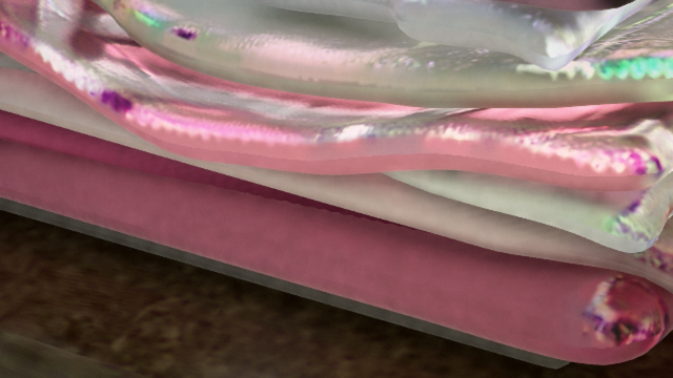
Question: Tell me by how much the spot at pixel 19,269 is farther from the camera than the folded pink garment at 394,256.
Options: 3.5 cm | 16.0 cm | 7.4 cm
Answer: 7.4 cm

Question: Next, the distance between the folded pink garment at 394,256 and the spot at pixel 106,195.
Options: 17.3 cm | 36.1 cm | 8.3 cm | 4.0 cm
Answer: 8.3 cm

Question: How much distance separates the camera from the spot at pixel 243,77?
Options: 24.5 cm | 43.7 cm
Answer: 43.7 cm

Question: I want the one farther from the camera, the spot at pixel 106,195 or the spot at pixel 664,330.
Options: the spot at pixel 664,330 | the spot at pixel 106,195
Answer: the spot at pixel 106,195

